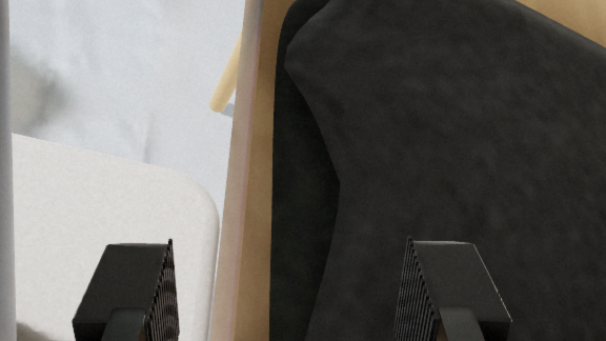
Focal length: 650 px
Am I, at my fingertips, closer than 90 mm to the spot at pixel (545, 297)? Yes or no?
Yes

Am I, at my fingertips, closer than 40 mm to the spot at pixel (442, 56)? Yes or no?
No

